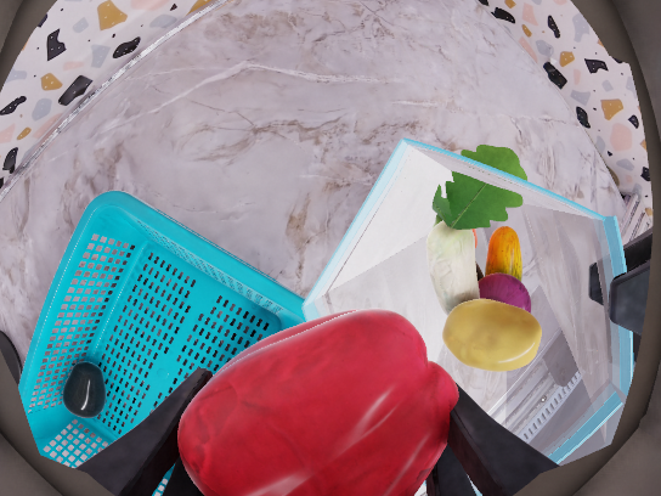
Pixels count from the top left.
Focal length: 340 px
| the long white vegetable at pixel column 472, row 201 depth value | 22.2 centimetres. |
| depth of the yellow brown potato at pixel column 481, row 323 | 25.9 centimetres. |
| depth of the teal plastic basket at pixel column 128, row 220 | 29.8 centimetres. |
| depth of the red food at pixel column 344, row 450 | 6.3 centimetres. |
